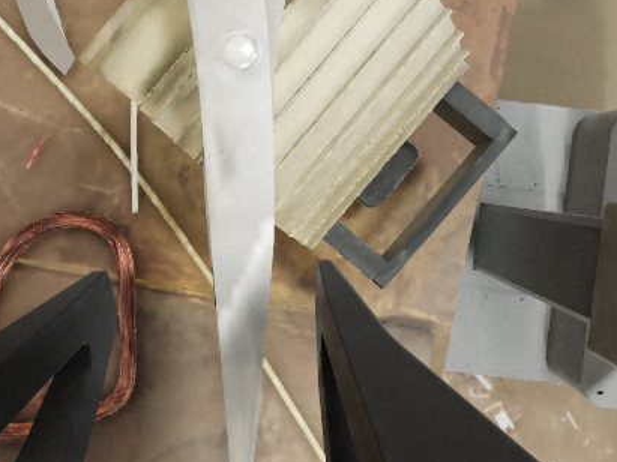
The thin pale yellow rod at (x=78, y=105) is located 0.234 m from the end effector's fingertips.
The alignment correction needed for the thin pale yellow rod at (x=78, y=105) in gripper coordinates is 0.113 m to the left and 0.040 m down.
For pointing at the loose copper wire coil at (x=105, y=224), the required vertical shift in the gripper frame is down.
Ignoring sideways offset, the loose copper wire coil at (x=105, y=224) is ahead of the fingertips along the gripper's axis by 0.160 m.
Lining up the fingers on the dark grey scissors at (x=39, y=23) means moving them 0.135 m to the left and 0.004 m up.
